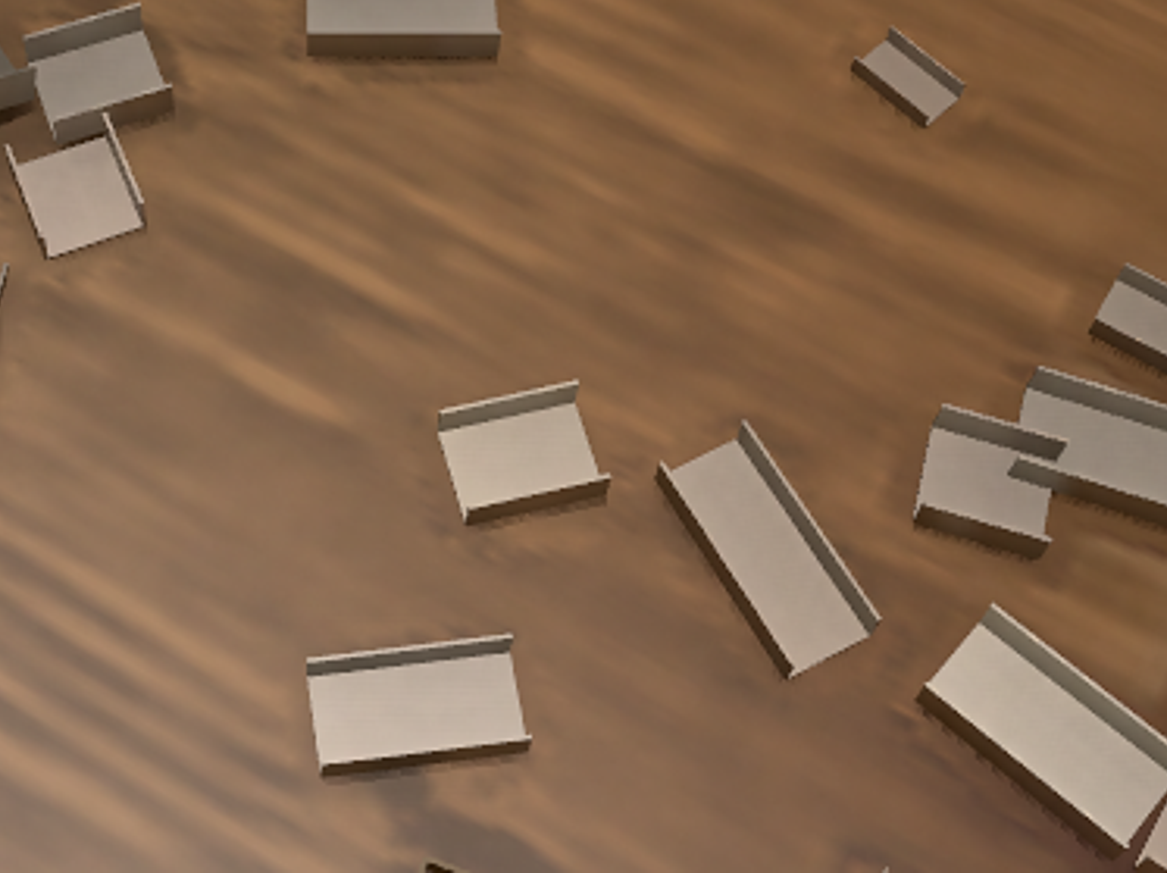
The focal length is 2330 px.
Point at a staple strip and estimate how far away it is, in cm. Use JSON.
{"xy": [811, 608], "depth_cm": 23.1}
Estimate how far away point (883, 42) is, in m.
0.267
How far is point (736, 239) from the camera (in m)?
0.255
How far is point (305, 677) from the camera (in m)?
0.229
